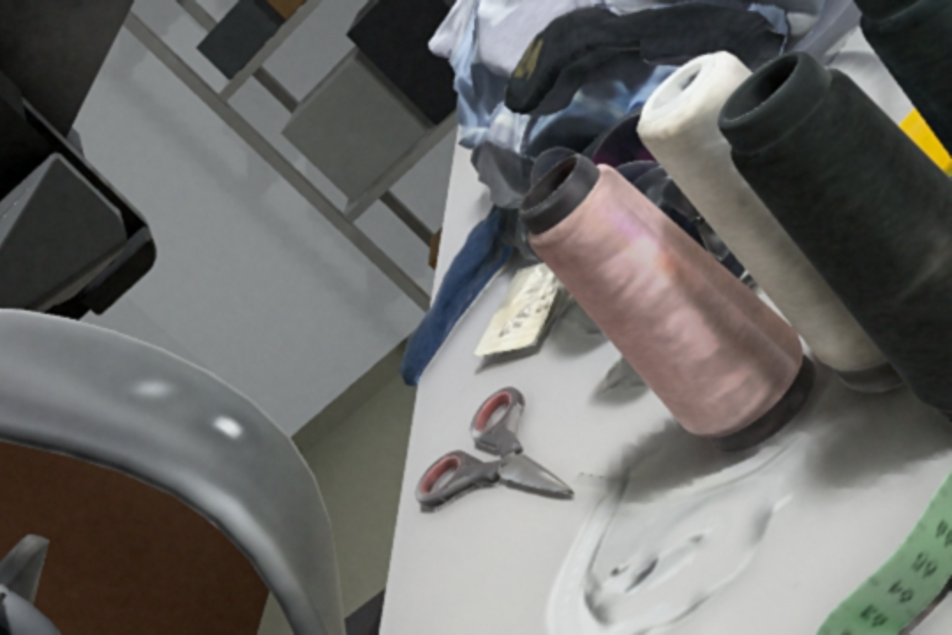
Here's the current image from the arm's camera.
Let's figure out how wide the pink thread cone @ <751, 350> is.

1.8 inches

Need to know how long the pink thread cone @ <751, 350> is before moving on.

5.0 inches

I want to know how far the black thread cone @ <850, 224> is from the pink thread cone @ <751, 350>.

3.9 inches

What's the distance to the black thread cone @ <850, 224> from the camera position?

12.7 inches

